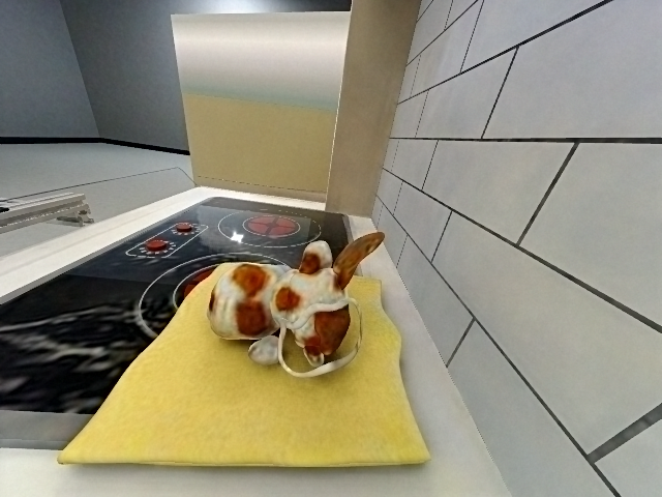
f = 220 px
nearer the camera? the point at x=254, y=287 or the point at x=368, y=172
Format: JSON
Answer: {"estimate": "point at x=254, y=287"}
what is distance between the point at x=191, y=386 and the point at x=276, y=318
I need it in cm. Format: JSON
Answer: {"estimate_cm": 3.7}
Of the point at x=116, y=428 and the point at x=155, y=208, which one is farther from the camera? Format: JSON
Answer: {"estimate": "point at x=155, y=208"}
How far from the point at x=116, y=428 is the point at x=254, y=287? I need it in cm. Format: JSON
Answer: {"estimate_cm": 5.6}
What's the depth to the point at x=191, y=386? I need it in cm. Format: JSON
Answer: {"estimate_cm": 8.0}
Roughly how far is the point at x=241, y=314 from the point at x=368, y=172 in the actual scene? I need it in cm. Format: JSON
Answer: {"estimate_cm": 26.9}
